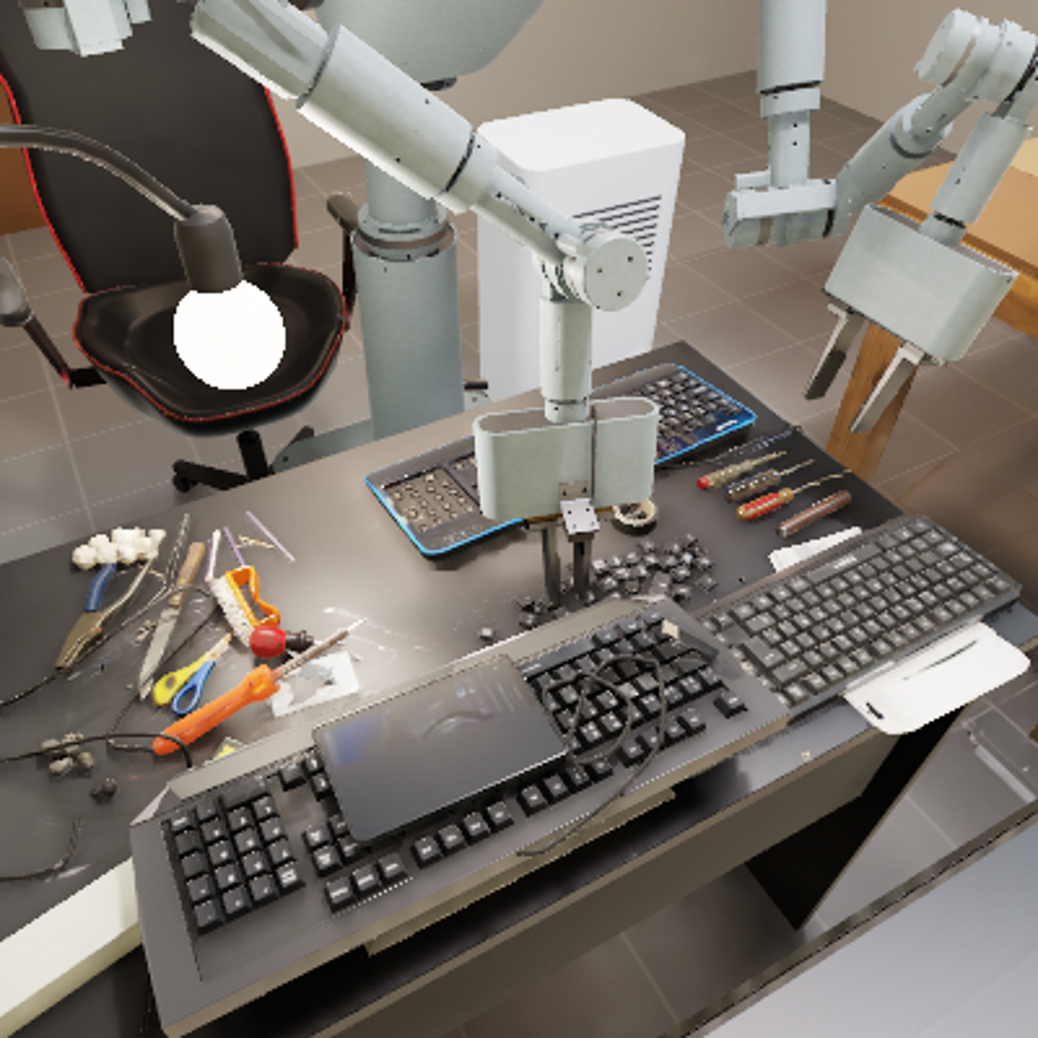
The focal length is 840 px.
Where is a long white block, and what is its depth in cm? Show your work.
Pixel: (86, 932)
Opposite edges: (12, 937), (57, 1004)
Apparent size = sqrt((57 - 12)^2 + (1004 - 937)^2) = 81 px
Physical size: about 5.7 cm
Depth = focal length * physical size / apparent size = 840 * 5.7 / 81 = 59.1 cm
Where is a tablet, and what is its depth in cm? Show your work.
Pixel: (496, 740)
Opposite edges: (332, 789), (539, 700)
Apparent size = sqrt((539 - 332)^2 + (789 - 700)^2) = 225 px
Physical size: about 16.8 cm
Depth = focal length * physical size / apparent size = 840 * 16.8 / 225 = 62.7 cm
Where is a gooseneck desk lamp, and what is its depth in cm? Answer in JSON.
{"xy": [216, 310], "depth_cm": 65.3}
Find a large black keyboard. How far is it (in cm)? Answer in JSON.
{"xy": [208, 852], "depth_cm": 57.9}
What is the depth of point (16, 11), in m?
1.452
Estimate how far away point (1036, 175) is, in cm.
145.8
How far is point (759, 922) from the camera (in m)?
1.411
